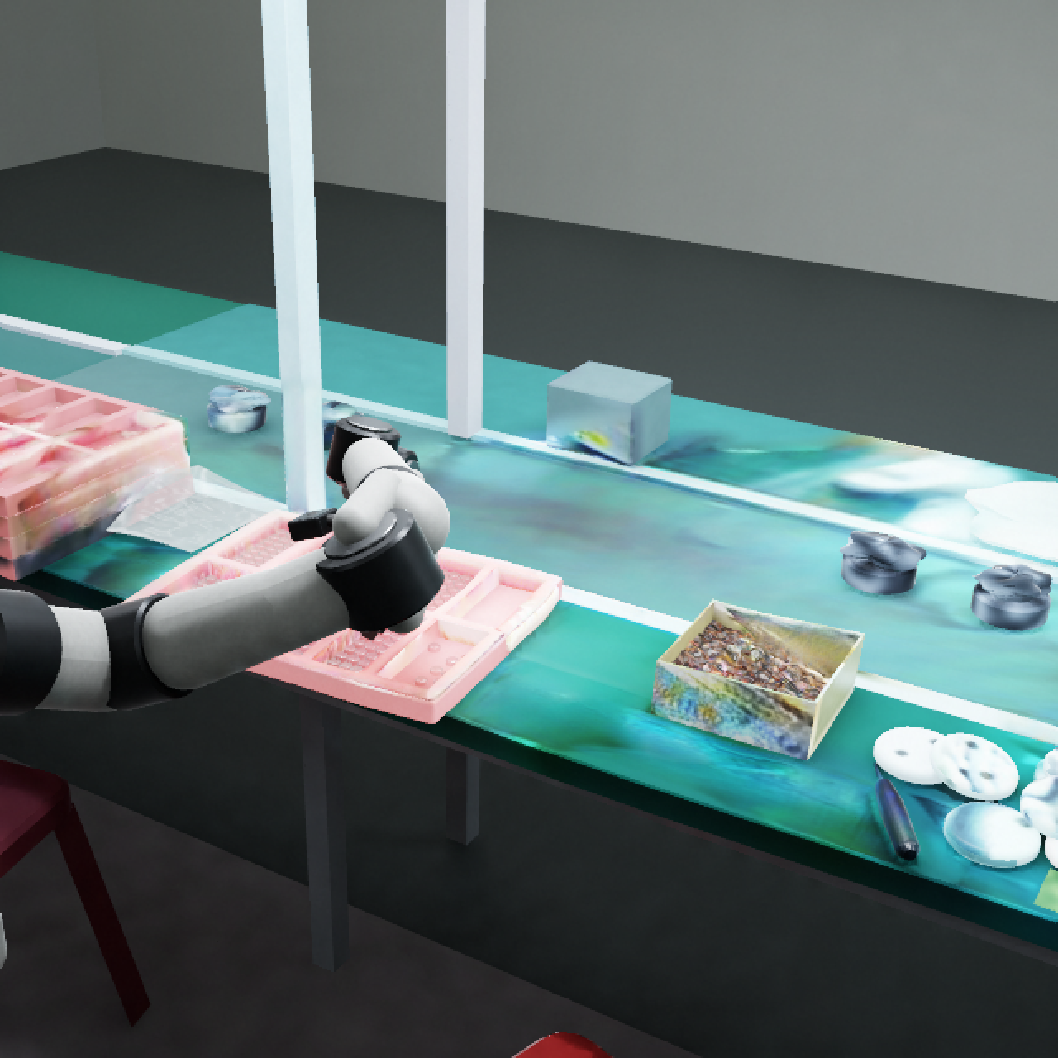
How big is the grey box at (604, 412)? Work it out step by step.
Actual size ≈ 19.0 cm
Edges: (547, 400), (669, 426)
Size in pixels = √((669 − 547)² + (426 − 400)²) = 125 px
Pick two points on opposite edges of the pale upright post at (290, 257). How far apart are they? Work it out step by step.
Actual size ≈ 5.2 cm
Edges: (274, 258), (317, 256)
Size in pixels = √((317 − 274)² + (258 − 256)²) = 43 px
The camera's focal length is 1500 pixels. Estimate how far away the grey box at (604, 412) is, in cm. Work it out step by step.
Distance from the camera = focal length × actual size / size in pixels = 1500 × 19.0 / 125 = 228.0 cm
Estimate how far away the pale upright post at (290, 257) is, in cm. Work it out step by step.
Distance from the camera = focal length × actual size / size in pixels = 1500 × 5.2 / 43 = 181.4 cm
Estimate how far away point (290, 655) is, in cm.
160.7
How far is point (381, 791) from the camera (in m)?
2.713
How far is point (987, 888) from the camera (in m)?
1.319
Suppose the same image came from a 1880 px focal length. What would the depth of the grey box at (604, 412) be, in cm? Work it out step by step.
Distance from the camera = focal length × actual size / size in pixels = 1880 × 19.0 / 125 = 285.8 cm
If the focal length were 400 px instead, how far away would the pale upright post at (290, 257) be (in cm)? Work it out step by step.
Distance from the camera = focal length × actual size / size in pixels = 400 × 5.2 / 43 = 48.4 cm
